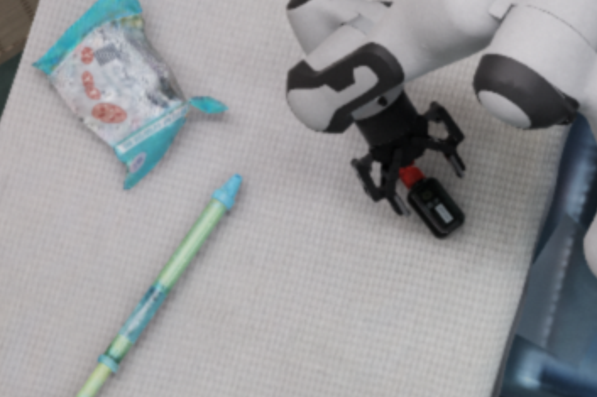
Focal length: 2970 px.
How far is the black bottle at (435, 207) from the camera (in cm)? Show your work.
True size ≈ 8.6 cm
Edges: (416, 182), (455, 233)
Size in pixels = sqrt((455 - 416)^2 + (233 - 182)^2) = 64 px
Depth = focal length * true size / size in pixels = 2970 * 8.6 / 64 = 399.1 cm
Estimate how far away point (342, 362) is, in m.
3.857
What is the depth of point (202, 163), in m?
3.949
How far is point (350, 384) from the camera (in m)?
3.848
